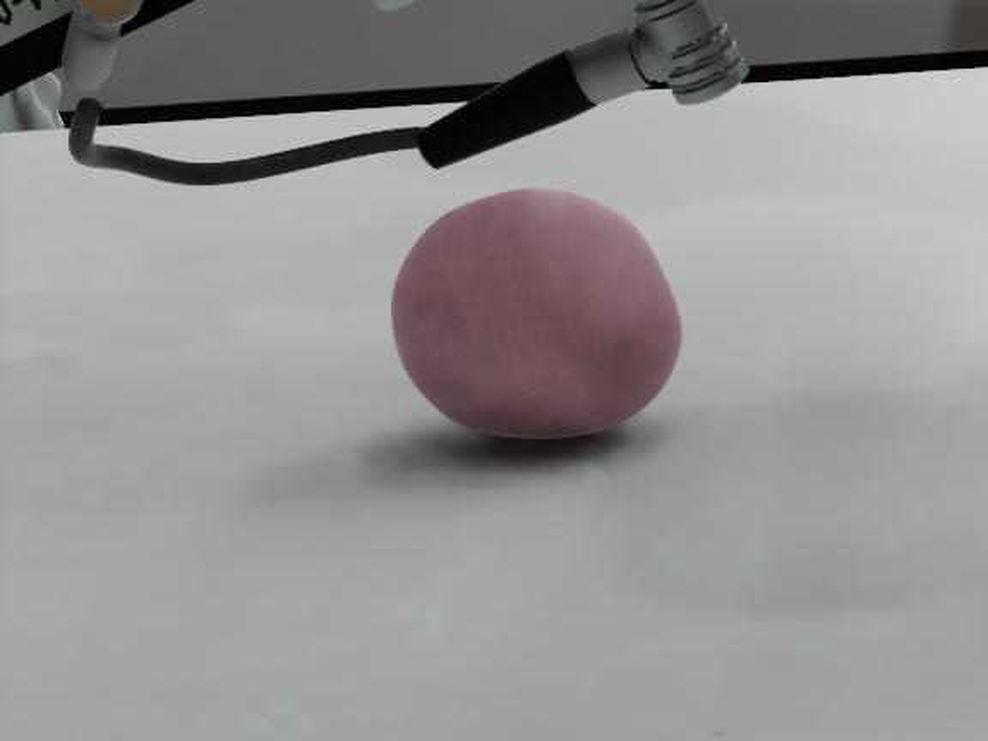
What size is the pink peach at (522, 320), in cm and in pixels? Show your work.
Physical span ≈ 6.5 cm
Edge pixels: (401, 361), (663, 273)
Apparent span = √((663 − 401)² + (361 − 273)²) = 276 px
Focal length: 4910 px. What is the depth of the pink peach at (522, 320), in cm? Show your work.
Distance = focal length × physical span ÷ apparent span = 4910 × 6.5 ÷ 276 = 115.6 cm
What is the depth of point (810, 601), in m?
1.017
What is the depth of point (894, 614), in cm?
100.2
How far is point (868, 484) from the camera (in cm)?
110.6
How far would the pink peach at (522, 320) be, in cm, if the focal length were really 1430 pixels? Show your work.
Distance = focal length × physical span ÷ apparent span = 1430 × 6.5 ÷ 276 = 33.7 cm
